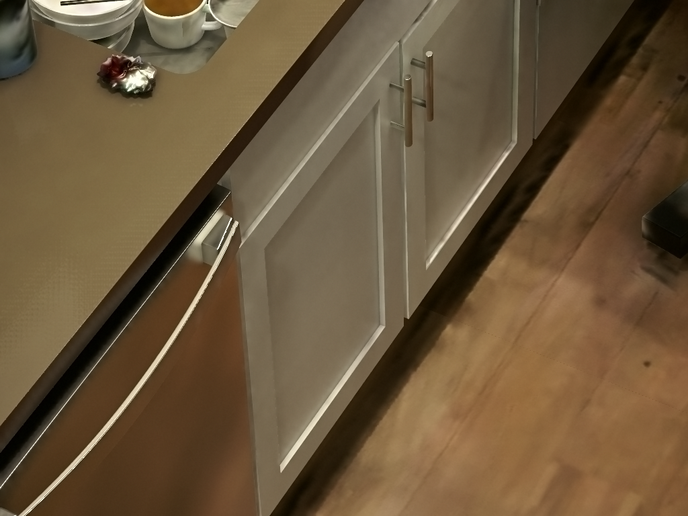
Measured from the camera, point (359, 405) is 4.2 metres away.
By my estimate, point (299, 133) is 3.5 metres from the camera.
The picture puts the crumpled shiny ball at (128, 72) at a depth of 3.3 metres.
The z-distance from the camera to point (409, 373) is 4.2 metres.
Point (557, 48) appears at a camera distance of 4.3 metres.
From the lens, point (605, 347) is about 4.3 metres away.
